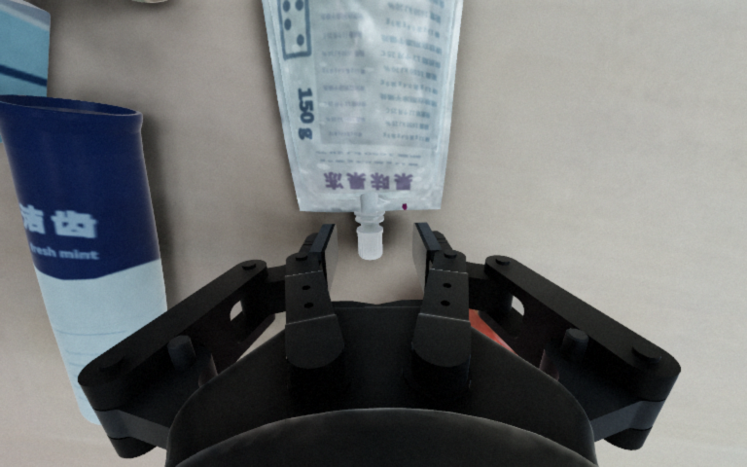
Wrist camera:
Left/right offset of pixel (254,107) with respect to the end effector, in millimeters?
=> I'd say 61 mm to the left.
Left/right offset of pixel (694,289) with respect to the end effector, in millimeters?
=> I'd say 208 mm to the right.
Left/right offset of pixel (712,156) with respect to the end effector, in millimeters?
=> I'd say 181 mm to the right.
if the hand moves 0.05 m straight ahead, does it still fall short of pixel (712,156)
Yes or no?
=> no
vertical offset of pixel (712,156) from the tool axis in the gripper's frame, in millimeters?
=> You'd move 43 mm up.
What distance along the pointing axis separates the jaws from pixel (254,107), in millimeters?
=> That'd be 20 mm.
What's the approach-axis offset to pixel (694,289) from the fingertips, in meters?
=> Roughly 0.019 m.
